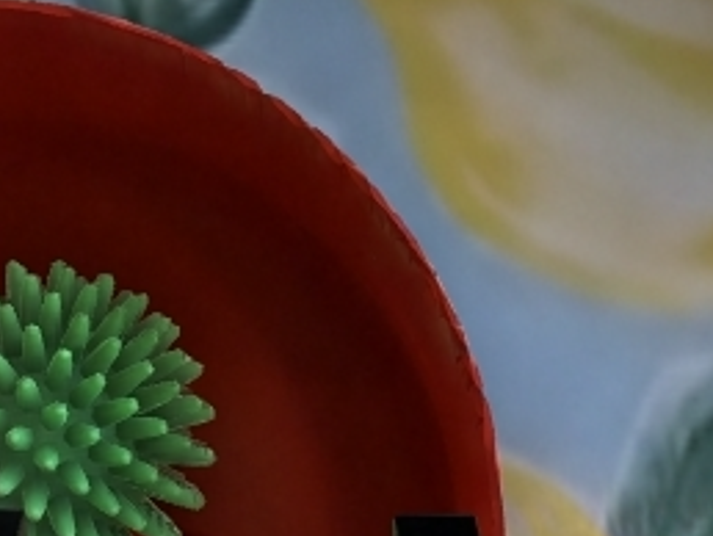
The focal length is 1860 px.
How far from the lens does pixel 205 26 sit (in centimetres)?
28.6

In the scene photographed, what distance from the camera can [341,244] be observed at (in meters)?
0.24

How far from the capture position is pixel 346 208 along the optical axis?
219 mm

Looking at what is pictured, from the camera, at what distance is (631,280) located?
27.8 centimetres

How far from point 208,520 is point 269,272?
0.114ft

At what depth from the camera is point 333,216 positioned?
0.748ft

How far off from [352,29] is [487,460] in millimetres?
106

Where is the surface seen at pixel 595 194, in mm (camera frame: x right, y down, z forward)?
(35, -11, 281)

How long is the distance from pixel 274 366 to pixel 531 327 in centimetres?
4.3

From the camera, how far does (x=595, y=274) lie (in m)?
0.28

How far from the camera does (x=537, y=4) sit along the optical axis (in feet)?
0.95

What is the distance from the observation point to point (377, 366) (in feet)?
0.81

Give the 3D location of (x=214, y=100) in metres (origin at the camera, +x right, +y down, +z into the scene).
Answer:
(-0.017, -0.020, 0.219)

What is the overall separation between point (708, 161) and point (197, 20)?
80 mm

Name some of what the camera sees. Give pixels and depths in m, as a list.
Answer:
- green spiky ball (70, 448): 0.217 m
